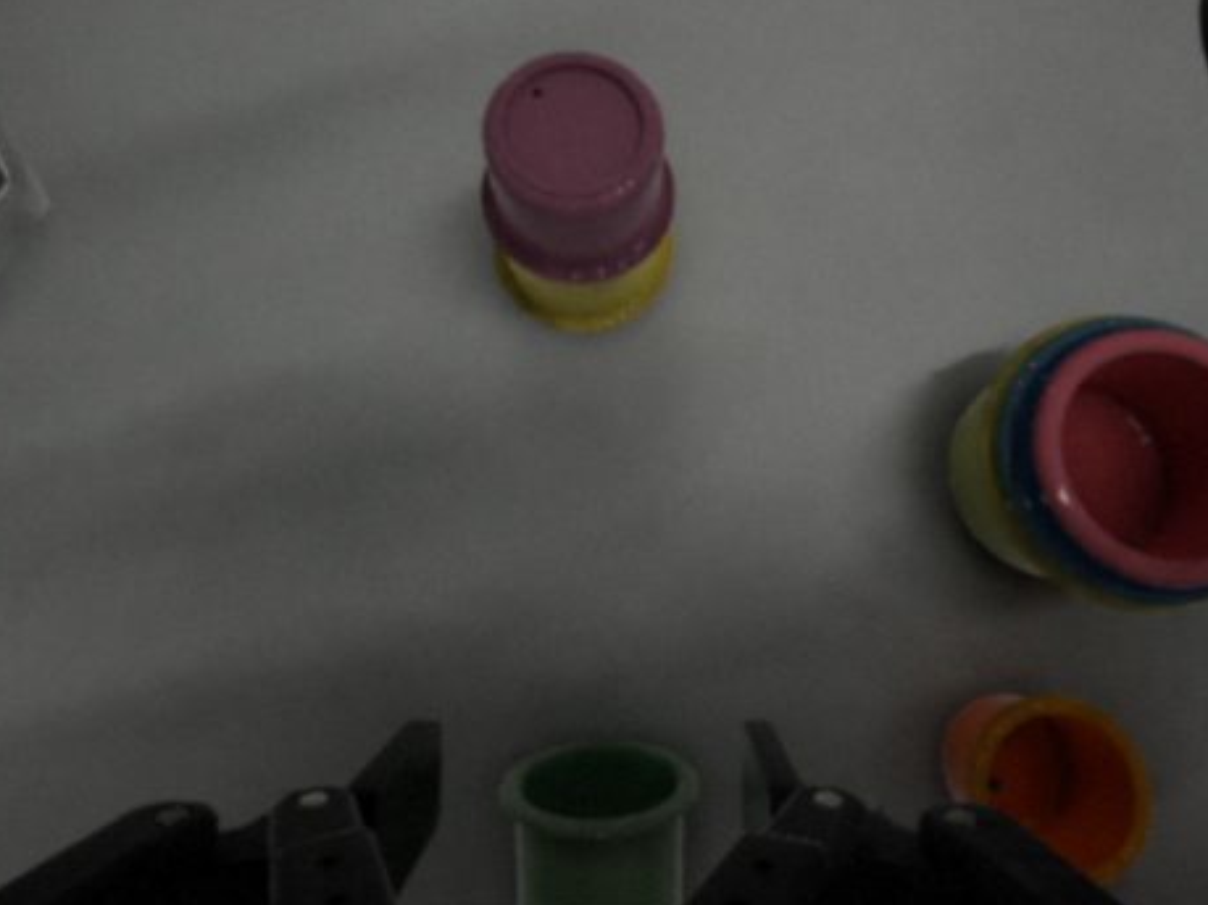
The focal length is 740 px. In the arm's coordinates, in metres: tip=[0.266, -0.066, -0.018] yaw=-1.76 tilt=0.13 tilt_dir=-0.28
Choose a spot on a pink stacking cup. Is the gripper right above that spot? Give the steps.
Pink stacking cup: at (572, 211)
Where the gripper would land: (603, 690)
Error right in the image ≈ -0.007 m
Error up in the image ≈ 0.130 m
Image right, in the arm's axes = (cos(yaw), sin(yaw)) = (cos(-1.76), sin(-1.76)) = (-0.188, -0.982)
Image up, in the arm's axes = (-sin(yaw), cos(yaw)) = (0.982, -0.188)
Move = error right × image right + error up × image up = -0.007 × (-0.188, -0.982) + 0.130 × (0.982, -0.188) = (0.129, -0.018) m
New position = tip + move = (0.266, -0.066) + (0.129, -0.018) = (0.395, -0.084) m
Distance to move = √(0.129² + (-0.018)²) = 0.130 m
Lined up (within 0.02 m)? 0.130 ≥ 0.02, so no
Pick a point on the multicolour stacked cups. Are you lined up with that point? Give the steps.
Multicolour stacked cups: at (1001, 538)
Where the gripper would land: (603, 690)
Error right in the image ≈ 0.124 m
Error up in the image ≈ 0.048 m
Image right, in the arm's axes = (cos(yaw), sin(yaw)) = (cos(-1.76), sin(-1.76)) = (-0.188, -0.982)
Image up, in the arm's axes = (-sin(yaw), cos(yaw)) = (0.982, -0.188)
Move = error right × image right + error up × image up = 0.124 × (-0.188, -0.982) + 0.048 × (0.982, -0.188) = (0.024, -0.131) m
New position = tip + move = (0.266, -0.066) + (0.024, -0.131) = (0.290, -0.197) m
Distance to move = √(0.024² + (-0.131)²) = 0.133 m
Lined up (within 0.02 m)? 0.133 ≥ 0.02, so no
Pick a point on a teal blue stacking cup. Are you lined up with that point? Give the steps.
Teal blue stacking cup: at (1072, 566)
Where the gripper would land: (603, 690)
Error right in the image ≈ 0.127 m
Error up in the image ≈ 0.040 m
Image right, in the arm's axes = (cos(yaw), sin(yaw)) = (cos(-1.76), sin(-1.76)) = (-0.188, -0.982)
Image up, in the arm's axes = (-sin(yaw), cos(yaw)) = (0.982, -0.188)
Move = error right × image right + error up × image up = 0.127 × (-0.188, -0.982) + 0.040 × (0.982, -0.188) = (0.015, -0.132) m
New position = tip + move = (0.266, -0.066) + (0.015, -0.132) = (0.281, -0.198) m
Distance to move = √(0.015² + (-0.132)²) = 0.133 m
Lined up (within 0.02 m)? 0.133 ≥ 0.02, so no
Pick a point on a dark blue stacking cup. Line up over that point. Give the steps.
Dark blue stacking cup: at (1127, 585)
Where the gripper would land: (603, 690)
Error right in the image ≈ 0.138 m
Error up in the image ≈ 0.036 m
Image right, in the arm's axes = (cos(yaw), sin(yaw)) = (cos(-1.76), sin(-1.76)) = (-0.188, -0.982)
Image up, in the arm's axes = (-sin(yaw), cos(yaw)) = (0.982, -0.188)
Move = error right × image right + error up × image up = 0.138 × (-0.188, -0.982) + 0.036 × (0.982, -0.188) = (0.009, -0.142) m
New position = tip + move = (0.266, -0.066) + (0.009, -0.142) = (0.275, -0.208) m
Distance to move = √(0.009² + (-0.142)²) = 0.142 m
Lined up to begin with (within 0.02 m)? 0.142 ≥ 0.02, so no
